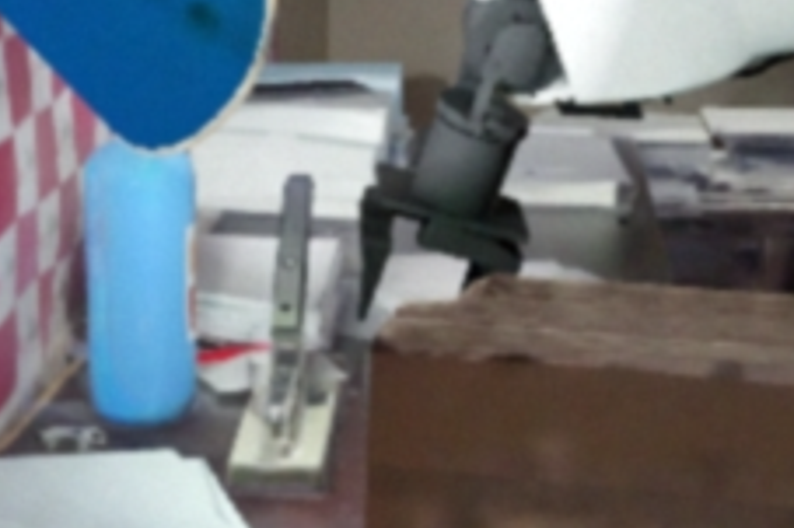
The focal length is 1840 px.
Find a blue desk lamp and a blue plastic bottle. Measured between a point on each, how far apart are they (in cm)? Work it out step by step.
Blue desk lamp: pixel (180, 1), depth ≈ 87.1 cm
Blue plastic bottle: pixel (134, 361), depth ≈ 130.1 cm
Gap across the image ≈ 16.4 cm
Depth gap = 130.1 − 87.1 = 43.0 cm
Total distance = √(gap across the image² + depth gap²) = √(16.4² + 43.0²) = 46.0 cm
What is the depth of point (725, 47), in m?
1.068
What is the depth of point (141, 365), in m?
1.301
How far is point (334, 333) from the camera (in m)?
1.532
